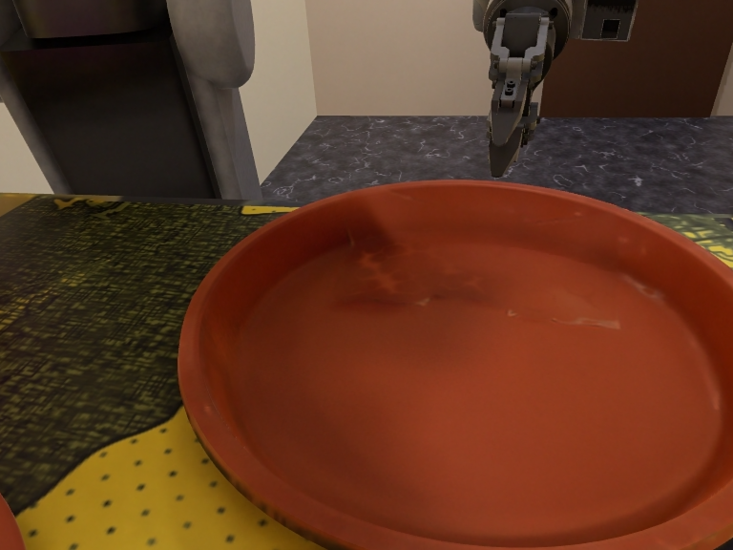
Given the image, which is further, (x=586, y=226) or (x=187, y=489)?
(x=586, y=226)

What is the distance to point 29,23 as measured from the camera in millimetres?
467

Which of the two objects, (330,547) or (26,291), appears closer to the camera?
(330,547)

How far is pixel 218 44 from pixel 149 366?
335 millimetres

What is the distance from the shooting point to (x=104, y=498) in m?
0.196

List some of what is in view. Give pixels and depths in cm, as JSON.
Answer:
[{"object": "orange plate", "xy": [330, 346], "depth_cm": 25.5}]

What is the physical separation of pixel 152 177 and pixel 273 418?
430 millimetres

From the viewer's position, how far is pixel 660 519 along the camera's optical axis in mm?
172

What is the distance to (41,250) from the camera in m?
0.356

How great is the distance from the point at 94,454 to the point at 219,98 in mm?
413

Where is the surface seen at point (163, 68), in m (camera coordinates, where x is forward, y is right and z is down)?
(0.488, -0.187, -0.190)

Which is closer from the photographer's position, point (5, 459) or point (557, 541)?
point (557, 541)

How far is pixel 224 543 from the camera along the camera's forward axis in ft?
0.586

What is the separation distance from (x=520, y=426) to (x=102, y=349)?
0.666 ft

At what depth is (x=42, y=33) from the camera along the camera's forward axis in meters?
0.469

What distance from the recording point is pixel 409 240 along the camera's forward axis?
1.097ft

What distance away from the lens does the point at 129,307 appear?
296 mm

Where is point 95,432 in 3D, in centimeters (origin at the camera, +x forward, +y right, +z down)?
(22.2, -11.3, 6.6)
